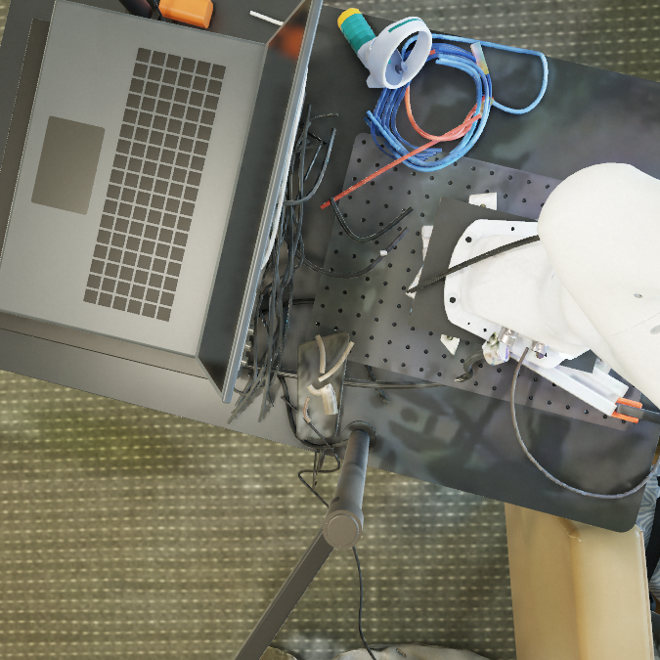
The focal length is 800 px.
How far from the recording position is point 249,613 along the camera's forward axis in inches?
72.31

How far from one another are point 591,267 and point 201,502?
1359 mm

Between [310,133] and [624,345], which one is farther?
[310,133]

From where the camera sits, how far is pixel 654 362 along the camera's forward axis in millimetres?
655

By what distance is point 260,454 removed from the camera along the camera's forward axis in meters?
1.814

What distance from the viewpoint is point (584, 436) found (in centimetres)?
109.4

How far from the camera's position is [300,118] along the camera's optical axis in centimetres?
109.4

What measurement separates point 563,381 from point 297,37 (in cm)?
55.6

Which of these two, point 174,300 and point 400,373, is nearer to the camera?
point 174,300

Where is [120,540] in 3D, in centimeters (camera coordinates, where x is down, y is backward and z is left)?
(48.5, -184.4, 48.3)

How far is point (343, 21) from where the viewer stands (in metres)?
1.054

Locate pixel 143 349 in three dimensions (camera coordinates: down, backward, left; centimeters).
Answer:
(2.5, -102.1, 24.0)

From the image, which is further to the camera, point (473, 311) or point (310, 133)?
point (310, 133)

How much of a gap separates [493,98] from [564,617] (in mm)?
778

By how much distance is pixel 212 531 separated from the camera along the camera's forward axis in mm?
1831

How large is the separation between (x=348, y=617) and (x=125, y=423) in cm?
67.3

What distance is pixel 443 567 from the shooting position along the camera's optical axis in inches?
71.10
